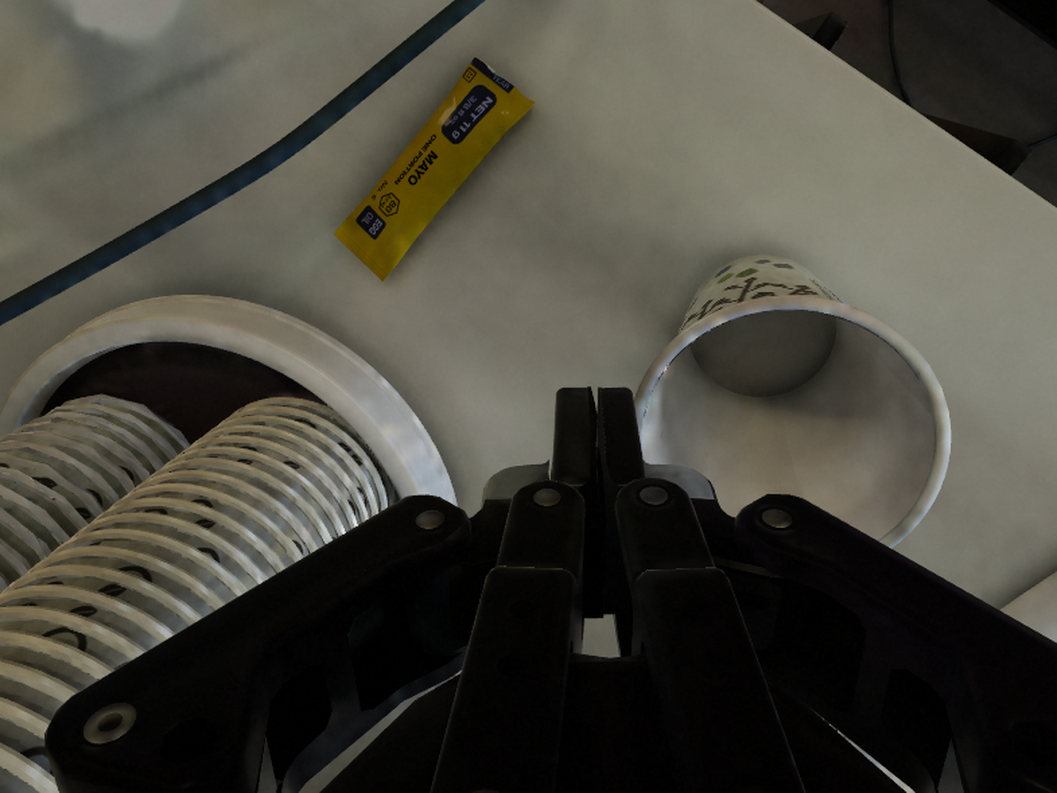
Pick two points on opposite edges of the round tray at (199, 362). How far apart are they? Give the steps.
True size ≈ 16.7 cm
Endpoints: (37, 359), (415, 414)
Size in pixels = √((415 − 37)² + (414 − 359)²) = 382 px
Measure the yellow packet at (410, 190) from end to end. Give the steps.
True size ≈ 9.8 cm
Endpoints: (355, 255), (504, 80)
Size in pixels = √((504 − 355)² + (255 − 80)²) = 230 px
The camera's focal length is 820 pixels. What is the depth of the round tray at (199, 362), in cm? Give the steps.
Distance = focal length × true size / size in pixels = 820 × 16.7 / 382 = 35.8 cm
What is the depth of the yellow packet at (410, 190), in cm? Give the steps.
Distance = focal length × true size / size in pixels = 820 × 9.8 / 230 = 34.9 cm
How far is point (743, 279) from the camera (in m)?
0.277
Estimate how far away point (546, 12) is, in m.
0.311
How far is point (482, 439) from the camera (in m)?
0.376
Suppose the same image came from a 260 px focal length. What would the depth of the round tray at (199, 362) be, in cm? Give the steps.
Distance = focal length × true size / size in pixels = 260 × 16.7 / 382 = 11.4 cm
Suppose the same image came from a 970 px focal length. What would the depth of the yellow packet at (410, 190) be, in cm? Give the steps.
Distance = focal length × true size / size in pixels = 970 × 9.8 / 230 = 41.3 cm
